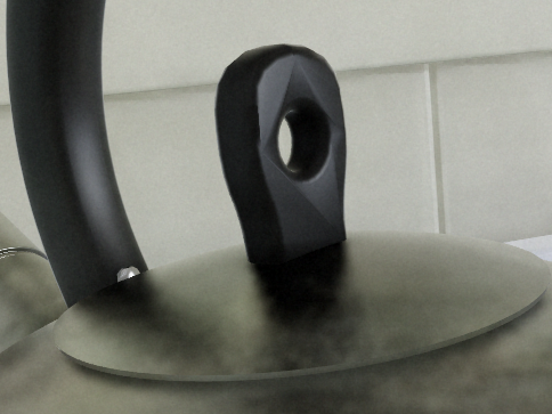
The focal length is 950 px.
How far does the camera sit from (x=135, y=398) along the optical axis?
12.1cm

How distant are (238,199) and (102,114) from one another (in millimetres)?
57

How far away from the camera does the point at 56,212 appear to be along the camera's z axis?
0.608 ft

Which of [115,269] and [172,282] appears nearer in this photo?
[172,282]

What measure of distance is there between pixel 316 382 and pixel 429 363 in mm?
14

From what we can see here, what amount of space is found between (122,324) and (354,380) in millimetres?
39

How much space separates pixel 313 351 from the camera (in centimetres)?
11.9

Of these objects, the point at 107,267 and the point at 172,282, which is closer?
the point at 172,282

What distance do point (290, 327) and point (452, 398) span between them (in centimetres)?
2.4

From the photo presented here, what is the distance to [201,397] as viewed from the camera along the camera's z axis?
117 millimetres

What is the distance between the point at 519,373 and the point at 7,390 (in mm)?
71

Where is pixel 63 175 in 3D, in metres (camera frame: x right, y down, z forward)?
(-0.040, -0.006, 0.185)

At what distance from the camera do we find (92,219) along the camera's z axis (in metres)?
0.187

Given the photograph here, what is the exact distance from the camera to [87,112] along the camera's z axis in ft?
0.615

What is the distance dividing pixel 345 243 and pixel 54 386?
1.98 inches

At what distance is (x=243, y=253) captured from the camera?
156 millimetres

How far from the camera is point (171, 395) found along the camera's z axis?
11.9 centimetres

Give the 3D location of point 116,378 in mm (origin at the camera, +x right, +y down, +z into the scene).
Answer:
(-21, 23, 127)

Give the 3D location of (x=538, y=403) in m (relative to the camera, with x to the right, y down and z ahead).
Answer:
(0.031, 0.023, 0.111)

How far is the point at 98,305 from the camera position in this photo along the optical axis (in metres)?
0.152
